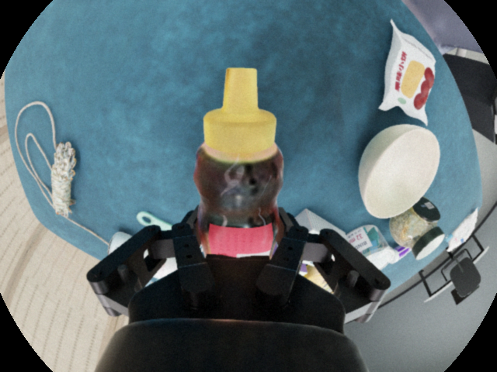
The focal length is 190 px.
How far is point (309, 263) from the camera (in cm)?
26.2
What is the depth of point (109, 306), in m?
0.056
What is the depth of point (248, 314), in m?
0.052
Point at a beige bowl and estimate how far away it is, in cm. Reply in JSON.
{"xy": [409, 175], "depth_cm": 18.3}
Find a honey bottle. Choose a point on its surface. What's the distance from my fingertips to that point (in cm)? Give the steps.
Where the fingertips would meet: pixel (240, 218), depth ≈ 15.3 cm
Honey bottle: pixel (248, 214), depth ≈ 10.6 cm
Forward = object depth - fingertip depth = 10.6 - 15.3 = -4.7 cm
Right of the fingertips ≈ 0.7 cm
Down from the fingertips ≈ -1.1 cm
Total distance = sqrt(forward^2 + right^2 + down^2) = sqrt((-4.7)^2 + 0.7^2 + (-1.1)^2) = 4.9 cm
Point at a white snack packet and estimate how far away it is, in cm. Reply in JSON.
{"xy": [404, 72], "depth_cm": 11.5}
